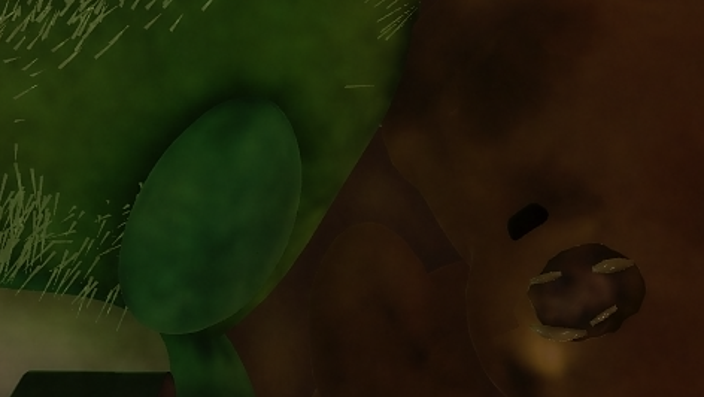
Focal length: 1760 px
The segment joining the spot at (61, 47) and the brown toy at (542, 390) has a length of 1.4 inches.
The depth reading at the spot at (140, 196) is 4.1 inches.
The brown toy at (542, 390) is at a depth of 4.3 inches.
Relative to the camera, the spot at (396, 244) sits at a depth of 4.8 inches.
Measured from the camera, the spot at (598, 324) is 4.2 inches away.
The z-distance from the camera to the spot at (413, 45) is 4.7 inches.
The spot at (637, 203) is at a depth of 4.3 inches.
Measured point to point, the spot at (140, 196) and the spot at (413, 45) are 0.9 inches apart.
